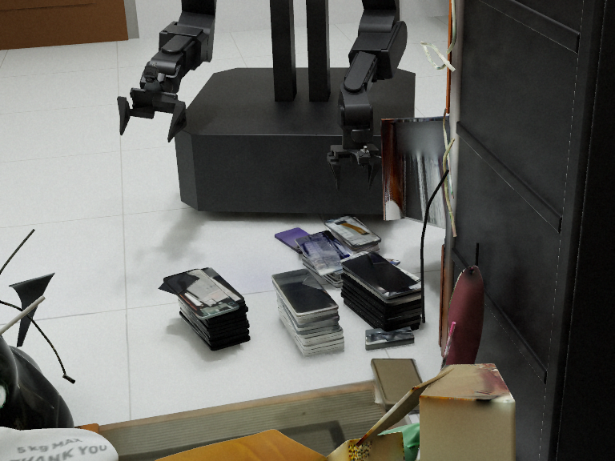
How far is the point at (331, 130) from where the picture was taken (centimetres)?
approx. 223 centimetres
How far into the scene is the point at (475, 234), counting from the camera (centimetres)?
approx. 150 centimetres
Between the point at (543, 254) and the point at (122, 100), what's closest to the camera?
the point at (543, 254)
Which one is closer to the lens, the point at (379, 365) or the point at (544, 291), in this image?
the point at (544, 291)
I want to know how far the point at (528, 150) is from the camera. (Unit: centimetres)
approx. 125 centimetres
How long would a straight line from the point at (544, 291) to the point at (528, 150) be (centimetres)?
approx. 20 centimetres
